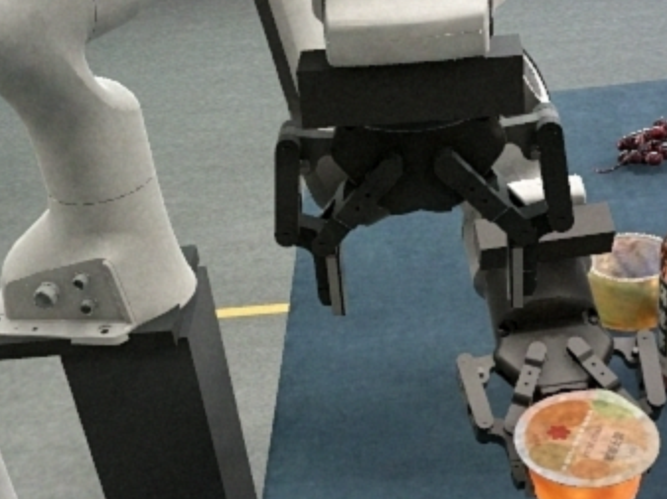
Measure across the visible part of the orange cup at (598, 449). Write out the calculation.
Actual span ≈ 8.5 cm
Endpoints: (531, 479), (655, 425)
Span in pixels = √((655 − 531)² + (479 − 425)²) = 135 px
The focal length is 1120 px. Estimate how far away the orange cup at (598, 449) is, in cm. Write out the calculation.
Distance from the camera = focal length × actual span ÷ span in pixels = 1120 × 8.5 ÷ 135 = 70.5 cm
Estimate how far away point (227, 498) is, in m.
1.28
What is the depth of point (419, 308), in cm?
112.9
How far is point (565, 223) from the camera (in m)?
0.55
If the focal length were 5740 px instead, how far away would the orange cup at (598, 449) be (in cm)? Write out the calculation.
Distance from the camera = focal length × actual span ÷ span in pixels = 5740 × 8.5 ÷ 135 = 361.4 cm
